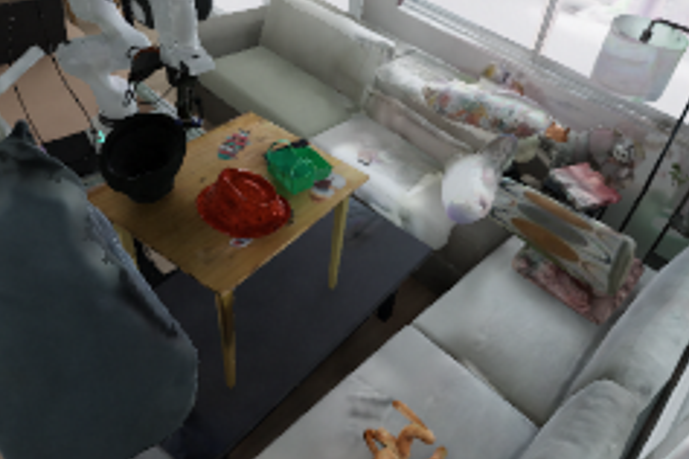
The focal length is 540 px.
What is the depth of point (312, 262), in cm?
204.8
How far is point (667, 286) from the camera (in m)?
1.799
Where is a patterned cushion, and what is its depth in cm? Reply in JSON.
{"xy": [542, 230], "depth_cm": 205.0}
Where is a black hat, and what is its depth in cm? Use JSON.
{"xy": [143, 143], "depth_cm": 148.8}
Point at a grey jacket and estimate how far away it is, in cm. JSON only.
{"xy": [39, 262], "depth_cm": 86.8}
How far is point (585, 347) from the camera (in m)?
1.955
